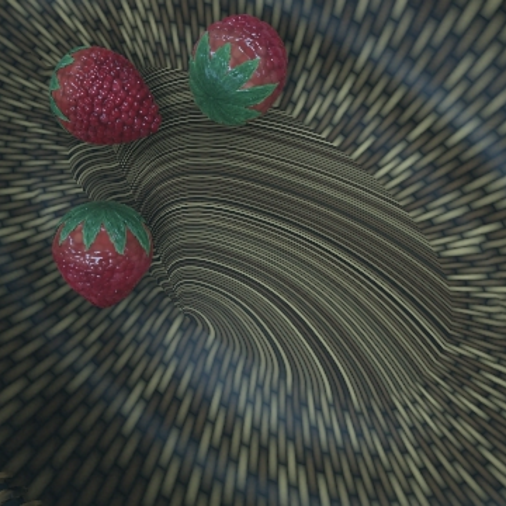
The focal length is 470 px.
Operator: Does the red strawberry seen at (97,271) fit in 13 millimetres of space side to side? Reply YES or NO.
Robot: NO.
